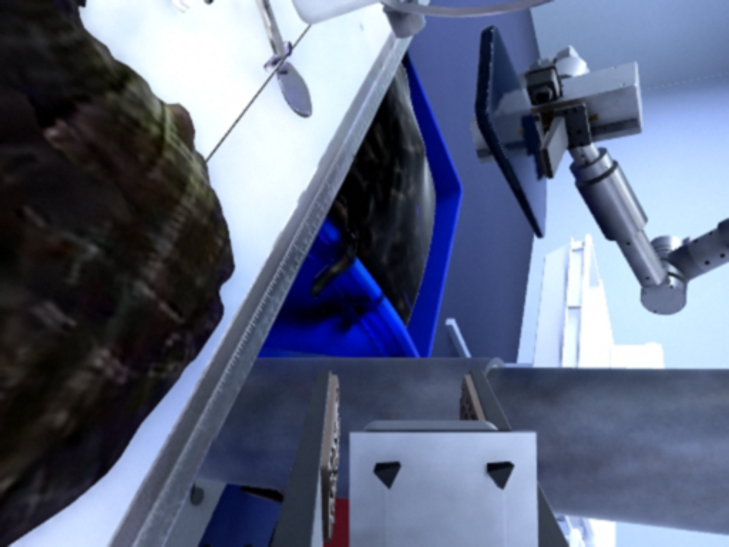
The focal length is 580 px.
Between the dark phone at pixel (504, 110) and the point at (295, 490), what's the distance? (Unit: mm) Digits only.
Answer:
304
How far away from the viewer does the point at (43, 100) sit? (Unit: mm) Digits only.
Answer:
254
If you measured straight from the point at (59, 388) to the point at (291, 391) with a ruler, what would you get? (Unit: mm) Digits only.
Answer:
394
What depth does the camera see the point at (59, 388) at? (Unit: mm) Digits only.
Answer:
250
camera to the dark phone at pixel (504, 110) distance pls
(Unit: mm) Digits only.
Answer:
371
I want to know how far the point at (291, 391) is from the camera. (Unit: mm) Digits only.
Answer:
632
